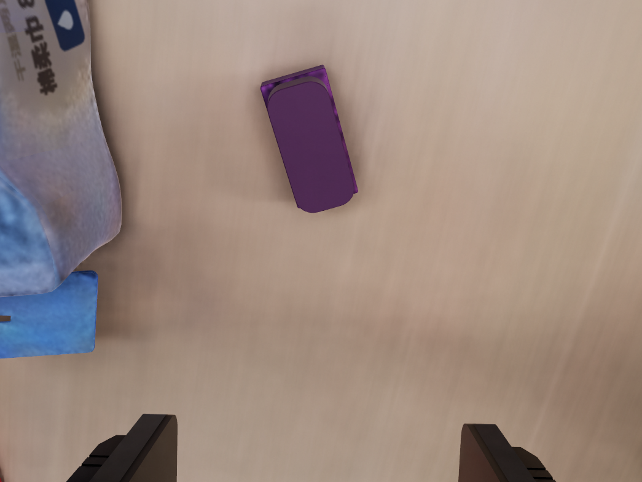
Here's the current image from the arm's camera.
Prompt: Work out how far the purple block at pixel (327, 169) is from the point at (279, 166). Answer in millimeters. Leave out the unit.
Response: 40

Prompt: ok so the purple block at pixel (327, 169) and the point at (365, 335), which one is further away from the camera in this shot
Response: point at (365, 335)

Prompt: Which is more close to camera, the point at (547, 151) or the point at (11, 131)?
Response: point at (11, 131)

Prompt: What distance separates the point at (553, 63) from the camera? Answer in millimeters. Leave out the unit.
Response: 323

Prompt: Which sits closer to the camera, the point at (279, 166) or the point at (536, 415), in this frame?
Response: point at (279, 166)

Prompt: how far apart the point at (553, 63) and the point at (348, 471)
Answer in millimeters. Leave out the unit.
Response: 265

Prompt: I need to know: is the point at (348, 471) over 200 millimeters from the camera? Write 1 for yes and 0 for no.
Response: 1

Prompt: The point at (365, 335) to the point at (11, 131), how far? Answer in millimeters. Leave out the unit.
Response: 208

